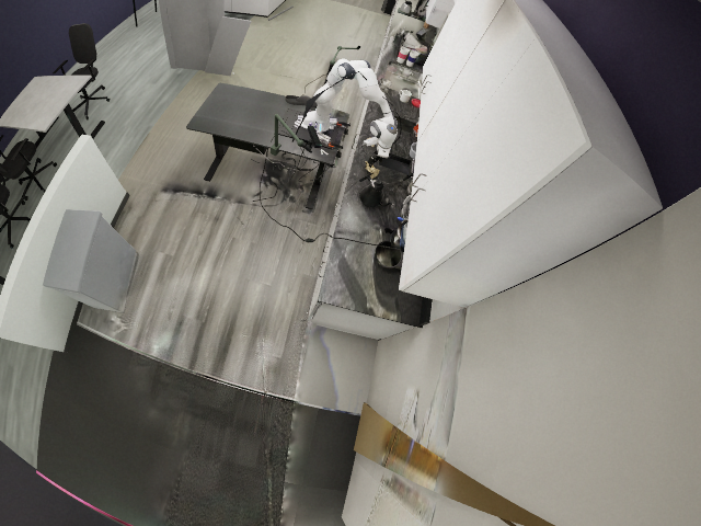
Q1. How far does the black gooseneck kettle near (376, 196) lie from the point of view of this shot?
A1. 73 inches

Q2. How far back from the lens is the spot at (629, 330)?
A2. 20 inches

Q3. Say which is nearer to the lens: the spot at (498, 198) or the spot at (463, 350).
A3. The spot at (498, 198)

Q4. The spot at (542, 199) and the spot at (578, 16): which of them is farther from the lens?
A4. The spot at (578, 16)

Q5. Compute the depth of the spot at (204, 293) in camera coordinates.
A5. 92 inches

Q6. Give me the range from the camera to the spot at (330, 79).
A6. 68 inches

